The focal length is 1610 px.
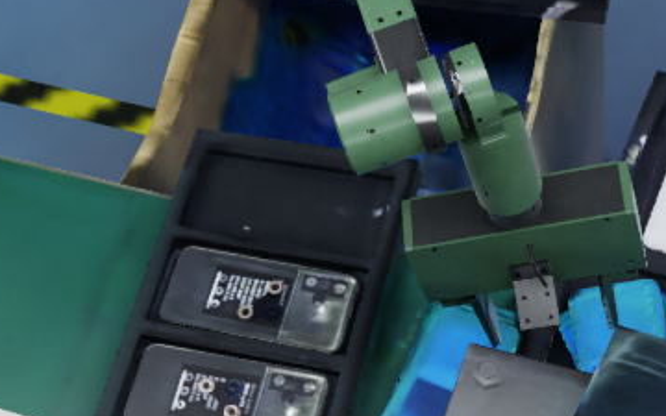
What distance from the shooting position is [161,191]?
68.35 inches

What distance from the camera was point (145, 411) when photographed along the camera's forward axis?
132.4 centimetres

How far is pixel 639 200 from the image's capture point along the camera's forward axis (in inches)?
57.56

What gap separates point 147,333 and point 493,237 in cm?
39.3

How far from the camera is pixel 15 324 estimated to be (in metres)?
1.413

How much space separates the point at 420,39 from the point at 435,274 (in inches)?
7.83

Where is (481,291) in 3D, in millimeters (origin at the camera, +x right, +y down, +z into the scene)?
(104, 58, 1135)

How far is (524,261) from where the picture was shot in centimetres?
110.4

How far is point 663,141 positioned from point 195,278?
17.89 inches

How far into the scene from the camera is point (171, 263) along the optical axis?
1.400 meters

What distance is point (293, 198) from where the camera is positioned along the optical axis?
1.415 m

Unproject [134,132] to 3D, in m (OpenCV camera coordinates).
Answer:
(-0.305, -0.116, 2.460)

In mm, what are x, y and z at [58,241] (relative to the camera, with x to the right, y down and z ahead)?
(-249, 30, 1452)

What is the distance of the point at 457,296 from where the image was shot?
1140 millimetres

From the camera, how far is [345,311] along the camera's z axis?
1344mm
